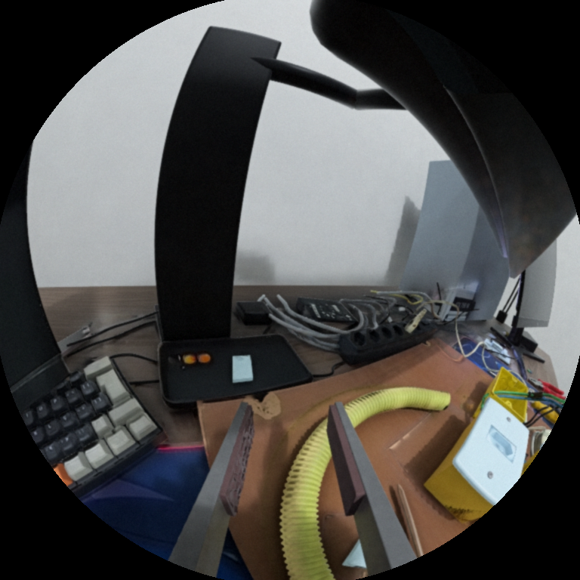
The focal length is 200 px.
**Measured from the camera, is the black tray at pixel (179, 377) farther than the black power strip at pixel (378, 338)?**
No.

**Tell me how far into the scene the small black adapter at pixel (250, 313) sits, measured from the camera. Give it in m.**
0.305

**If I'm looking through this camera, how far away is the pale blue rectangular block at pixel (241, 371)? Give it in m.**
0.200

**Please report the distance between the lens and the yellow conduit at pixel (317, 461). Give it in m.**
0.104

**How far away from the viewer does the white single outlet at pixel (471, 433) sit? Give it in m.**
0.089

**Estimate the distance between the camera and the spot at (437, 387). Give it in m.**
0.211

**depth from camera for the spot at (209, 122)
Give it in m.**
0.143

